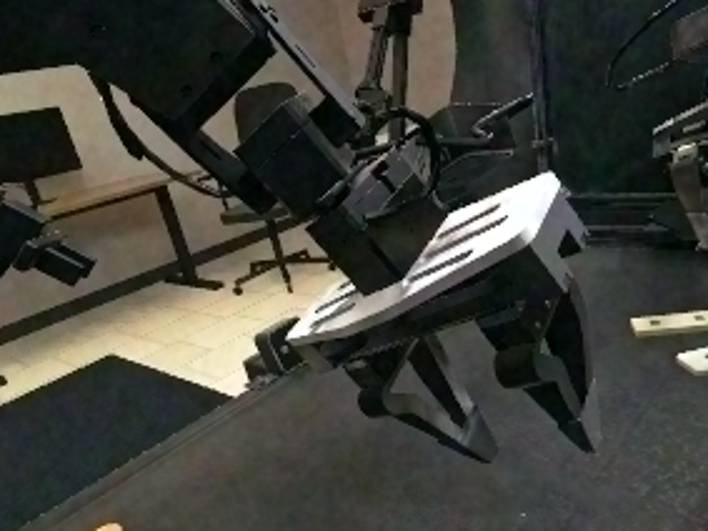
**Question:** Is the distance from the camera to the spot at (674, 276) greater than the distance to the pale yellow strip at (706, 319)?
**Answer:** yep

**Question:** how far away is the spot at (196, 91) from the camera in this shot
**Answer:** 21.0 cm

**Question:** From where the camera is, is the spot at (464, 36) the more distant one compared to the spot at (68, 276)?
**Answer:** yep

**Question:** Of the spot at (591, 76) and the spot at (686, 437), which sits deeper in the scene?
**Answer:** the spot at (591, 76)

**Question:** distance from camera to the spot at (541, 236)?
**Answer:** 18.6 cm

